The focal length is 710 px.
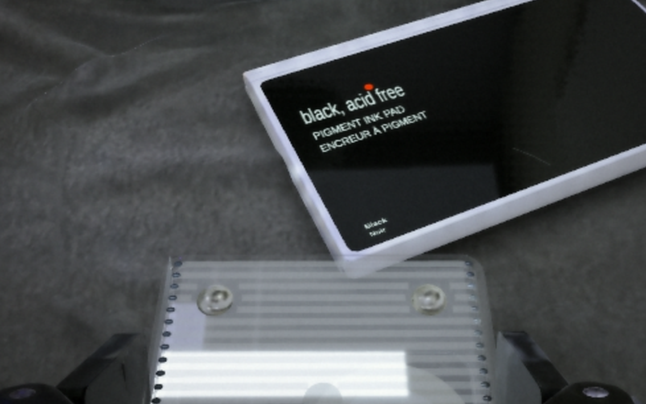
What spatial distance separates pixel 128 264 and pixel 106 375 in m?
0.149

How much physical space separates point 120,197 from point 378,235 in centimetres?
11.3

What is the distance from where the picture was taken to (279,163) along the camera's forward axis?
0.304 meters

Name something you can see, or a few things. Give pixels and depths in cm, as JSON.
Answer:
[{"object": "black white box", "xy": [514, 81], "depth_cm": 31.1}]

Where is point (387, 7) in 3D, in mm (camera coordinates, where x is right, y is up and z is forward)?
(34, 101, 370)

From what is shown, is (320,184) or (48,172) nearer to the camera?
(320,184)

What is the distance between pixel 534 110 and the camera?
0.300m

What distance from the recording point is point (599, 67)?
31.4cm

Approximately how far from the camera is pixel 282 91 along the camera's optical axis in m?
0.313

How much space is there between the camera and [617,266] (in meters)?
0.269

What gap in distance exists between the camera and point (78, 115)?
33.3 cm

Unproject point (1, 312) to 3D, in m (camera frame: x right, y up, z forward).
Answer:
(-0.120, -0.041, 0.271)

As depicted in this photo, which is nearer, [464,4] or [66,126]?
[66,126]

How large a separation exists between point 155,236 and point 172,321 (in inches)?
5.07

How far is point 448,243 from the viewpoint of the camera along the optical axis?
0.281 m

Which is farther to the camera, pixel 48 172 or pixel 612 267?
pixel 48 172

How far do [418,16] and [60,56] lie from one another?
0.587 ft

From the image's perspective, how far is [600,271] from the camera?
26.9 centimetres
